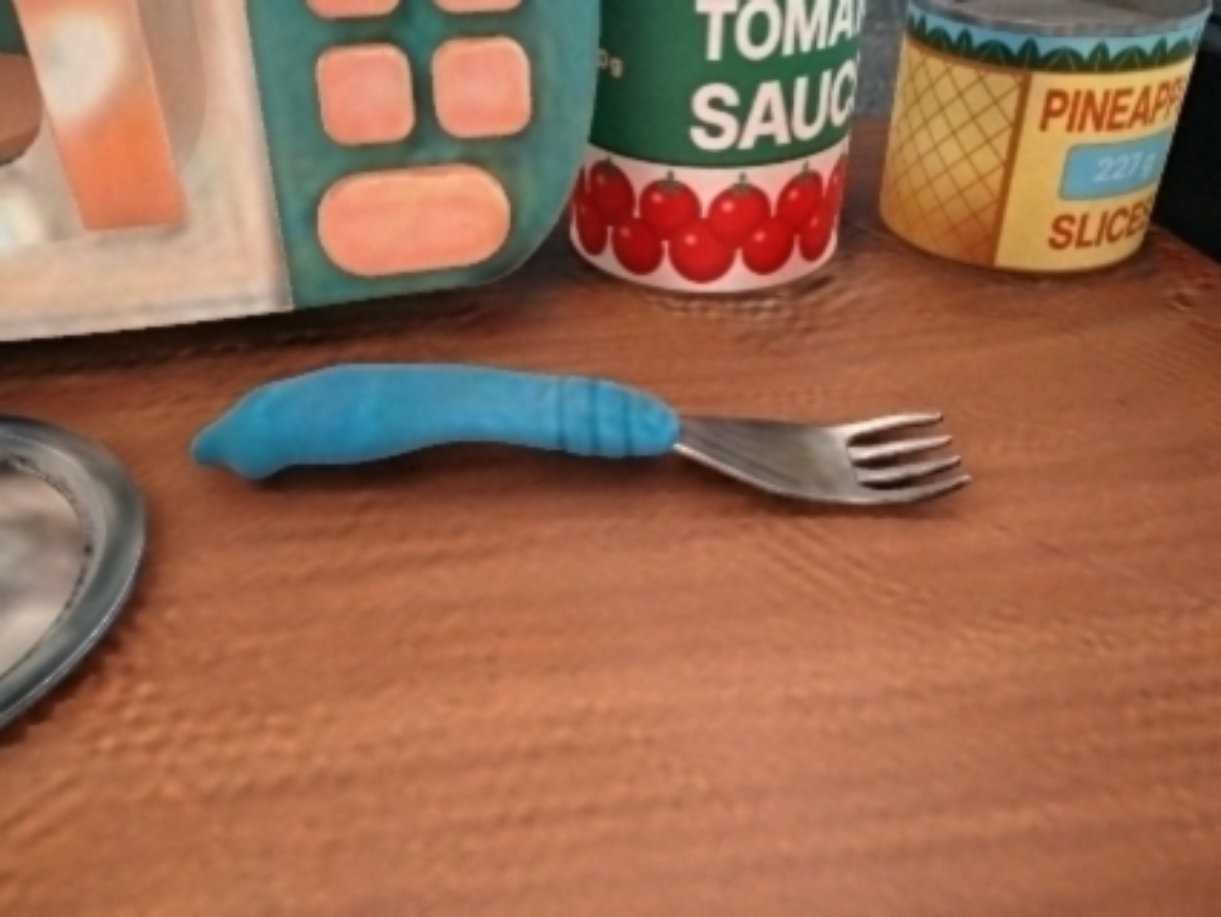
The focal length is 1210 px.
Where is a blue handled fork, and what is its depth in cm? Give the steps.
Location: (786, 459)
Endpoints: (227, 415), (938, 449)
Span in pixels = √((938 − 227)² + (449 − 415)²) = 712 px
True span ≈ 12.3 cm
Distance from the camera = focal length × true span / span in pixels = 1210 × 12.3 / 712 = 20.9 cm
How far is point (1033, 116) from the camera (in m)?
0.261
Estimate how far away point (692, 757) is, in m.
0.160
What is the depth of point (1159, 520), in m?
0.205
